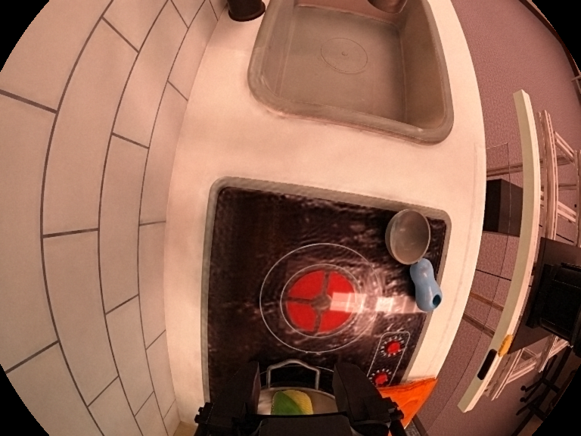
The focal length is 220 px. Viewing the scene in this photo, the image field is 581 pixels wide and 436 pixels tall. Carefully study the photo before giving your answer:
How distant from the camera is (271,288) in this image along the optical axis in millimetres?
155

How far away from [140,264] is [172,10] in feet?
0.579

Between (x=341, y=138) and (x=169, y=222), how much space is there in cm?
14.7

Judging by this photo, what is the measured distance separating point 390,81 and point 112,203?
0.293 m

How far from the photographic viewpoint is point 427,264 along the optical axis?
134 mm

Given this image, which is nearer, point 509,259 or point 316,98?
point 316,98

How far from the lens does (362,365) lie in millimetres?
157

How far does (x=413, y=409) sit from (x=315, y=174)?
0.274 m

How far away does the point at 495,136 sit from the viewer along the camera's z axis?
774 mm

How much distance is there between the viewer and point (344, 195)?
15.2 cm

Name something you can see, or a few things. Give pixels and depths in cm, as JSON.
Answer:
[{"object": "scoop", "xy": [414, 228], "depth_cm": 14.7}]

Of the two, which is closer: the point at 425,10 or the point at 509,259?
the point at 425,10

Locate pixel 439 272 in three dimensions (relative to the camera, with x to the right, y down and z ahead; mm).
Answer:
(124, 46, 154)

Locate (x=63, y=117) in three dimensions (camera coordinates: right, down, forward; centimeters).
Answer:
(-9.3, -4.1, 5.0)

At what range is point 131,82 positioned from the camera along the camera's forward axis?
0.086 meters

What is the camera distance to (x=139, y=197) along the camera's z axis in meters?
0.120

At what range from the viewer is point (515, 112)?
2.507ft

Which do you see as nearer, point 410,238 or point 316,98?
point 410,238
